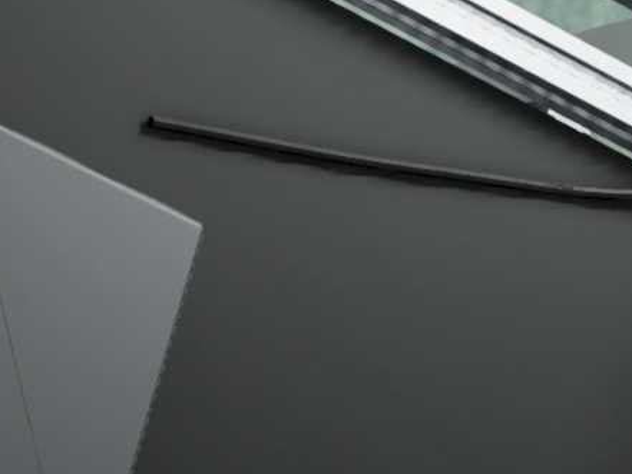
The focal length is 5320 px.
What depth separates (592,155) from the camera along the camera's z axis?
9.042 feet

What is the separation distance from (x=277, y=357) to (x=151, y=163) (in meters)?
0.12

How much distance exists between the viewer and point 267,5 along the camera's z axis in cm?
265.3

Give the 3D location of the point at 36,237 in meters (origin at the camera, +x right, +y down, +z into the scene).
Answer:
(-0.130, 0.000, 2.479)

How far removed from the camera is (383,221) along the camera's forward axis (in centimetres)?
267.6

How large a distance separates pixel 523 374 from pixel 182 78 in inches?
9.70

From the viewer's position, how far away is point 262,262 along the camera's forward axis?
2632 mm

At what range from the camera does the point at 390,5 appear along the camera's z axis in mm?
2674

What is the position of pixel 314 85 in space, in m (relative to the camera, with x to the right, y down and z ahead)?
(-0.001, -0.076, 2.663)

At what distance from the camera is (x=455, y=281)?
2697 millimetres

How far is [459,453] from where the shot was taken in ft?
8.81

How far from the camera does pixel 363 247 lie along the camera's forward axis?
2668 millimetres

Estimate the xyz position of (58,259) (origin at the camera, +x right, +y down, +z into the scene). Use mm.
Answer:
(-121, 11, 2484)

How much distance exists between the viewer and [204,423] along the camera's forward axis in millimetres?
2602

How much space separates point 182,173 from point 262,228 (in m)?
0.05

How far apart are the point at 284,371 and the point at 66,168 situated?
199 mm
